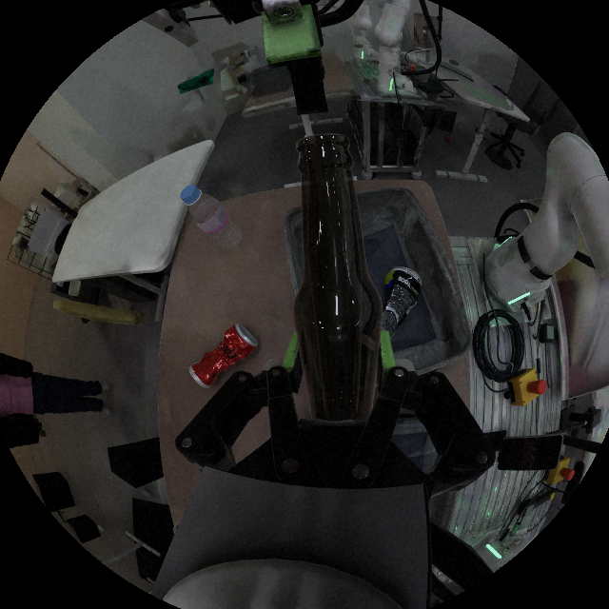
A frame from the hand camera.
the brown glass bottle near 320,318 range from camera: 10.8 cm
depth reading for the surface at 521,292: 33.2 cm
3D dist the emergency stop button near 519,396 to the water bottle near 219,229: 74.3 cm
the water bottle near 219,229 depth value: 36.9 cm
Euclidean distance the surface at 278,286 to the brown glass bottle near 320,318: 30.2 cm
